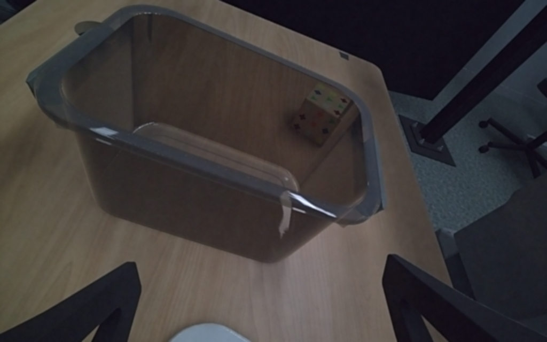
### How far does pixel column 429, row 95 lie from the point of view of this shot, in metres? Answer in JSON.
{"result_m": 1.752}

### Looking at this photo, what's the depth of the clear plastic storage box at column 235, row 177, in metres? Answer in JSON.
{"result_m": 0.184}

### If you measured from the camera, would pixel column 328, row 52 or pixel column 423, row 94 be closer? Answer in JSON.
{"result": "pixel column 328, row 52"}

### How distant is pixel column 420, row 146 from the clear plastic storage box at column 235, row 177, in metres? Answer in JSON.
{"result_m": 1.775}

### Between pixel column 14, row 121 and pixel column 445, row 185, which is at greater depth? Answer in JSON.
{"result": "pixel column 445, row 185"}

### Camera distance of pixel column 334, row 300, in metres? Answer in JSON.
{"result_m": 0.302}

